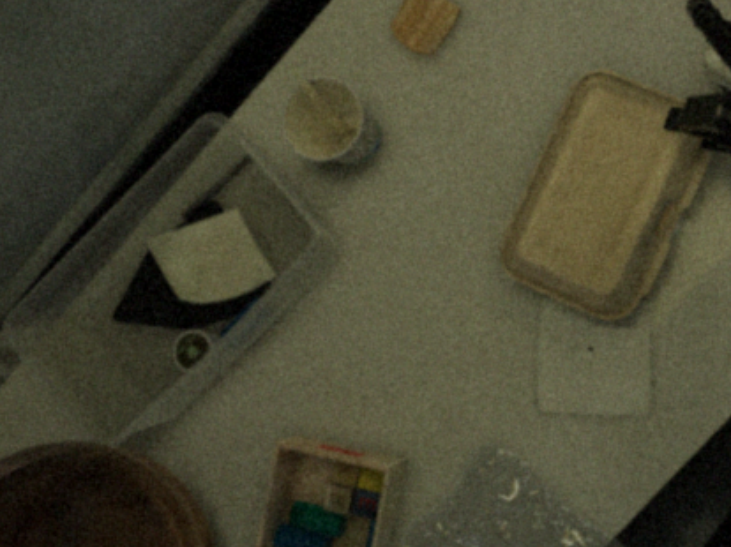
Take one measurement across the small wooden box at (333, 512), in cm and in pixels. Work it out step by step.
Physical span ≈ 14.4 cm
Opposite edges: (264, 499), (395, 525)
Span in the image = √((395 − 264)² + (525 − 499)²) = 134 px
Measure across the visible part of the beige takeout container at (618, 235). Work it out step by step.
Physical span ≈ 24.4 cm
Opposite edges: (559, 300), (656, 88)
Span in the image = √((656 − 559)² + (300 − 88)²) = 233 px
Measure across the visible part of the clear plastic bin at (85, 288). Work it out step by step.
Physical span ≈ 35.5 cm
Opposite edges: (54, 401), (280, 175)
Span in the image = √((280 − 54)² + (401 − 175)²) = 320 px
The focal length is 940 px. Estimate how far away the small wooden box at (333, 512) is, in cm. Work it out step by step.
Depth = focal length × physical span ÷ span in the image = 940 × 14.4 ÷ 134 = 101.0 cm
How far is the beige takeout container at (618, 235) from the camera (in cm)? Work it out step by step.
Depth = focal length × physical span ÷ span in the image = 940 × 24.4 ÷ 233 = 98.4 cm
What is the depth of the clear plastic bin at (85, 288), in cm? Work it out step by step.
Depth = focal length × physical span ÷ span in the image = 940 × 35.5 ÷ 320 = 104.3 cm
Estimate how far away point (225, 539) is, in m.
1.093
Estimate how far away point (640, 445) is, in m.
1.006
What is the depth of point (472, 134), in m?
1.061
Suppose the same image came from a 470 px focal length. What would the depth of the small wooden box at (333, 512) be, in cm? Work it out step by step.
Depth = focal length × physical span ÷ span in the image = 470 × 14.4 ÷ 134 = 50.5 cm
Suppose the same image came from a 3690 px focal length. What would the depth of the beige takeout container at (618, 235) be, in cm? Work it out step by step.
Depth = focal length × physical span ÷ span in the image = 3690 × 24.4 ÷ 233 = 386.4 cm
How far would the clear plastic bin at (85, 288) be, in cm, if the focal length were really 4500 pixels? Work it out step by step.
Depth = focal length × physical span ÷ span in the image = 4500 × 35.5 ÷ 320 = 499.2 cm
